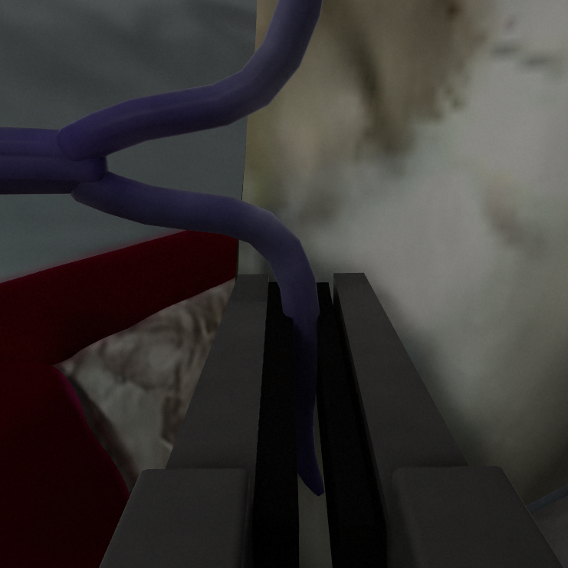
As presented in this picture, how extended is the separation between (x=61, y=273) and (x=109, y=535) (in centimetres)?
20.3

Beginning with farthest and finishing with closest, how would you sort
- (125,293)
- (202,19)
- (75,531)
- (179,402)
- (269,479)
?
(125,293) > (202,19) > (179,402) > (75,531) > (269,479)

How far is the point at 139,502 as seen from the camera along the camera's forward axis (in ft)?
0.11

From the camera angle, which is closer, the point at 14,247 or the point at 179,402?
the point at 179,402

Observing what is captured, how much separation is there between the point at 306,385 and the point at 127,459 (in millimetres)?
279

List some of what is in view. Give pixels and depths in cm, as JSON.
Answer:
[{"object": "purple hanger", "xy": [85, 168], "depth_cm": 6.0}]

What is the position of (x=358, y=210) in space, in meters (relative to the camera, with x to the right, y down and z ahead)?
(0.012, -0.011, 0.094)

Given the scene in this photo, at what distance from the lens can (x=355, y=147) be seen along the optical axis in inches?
3.79

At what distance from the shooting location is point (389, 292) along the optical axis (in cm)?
9.2

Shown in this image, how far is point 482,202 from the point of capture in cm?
9.2

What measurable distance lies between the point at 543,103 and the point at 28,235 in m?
0.40

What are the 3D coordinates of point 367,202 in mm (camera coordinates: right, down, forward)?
(13, -13, 94)

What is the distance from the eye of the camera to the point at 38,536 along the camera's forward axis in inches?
10.10

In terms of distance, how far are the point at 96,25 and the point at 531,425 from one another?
14.31 inches

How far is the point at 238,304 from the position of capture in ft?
0.23

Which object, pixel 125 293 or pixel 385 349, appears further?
pixel 125 293

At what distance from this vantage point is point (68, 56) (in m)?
0.37

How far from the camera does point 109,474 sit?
0.970 ft
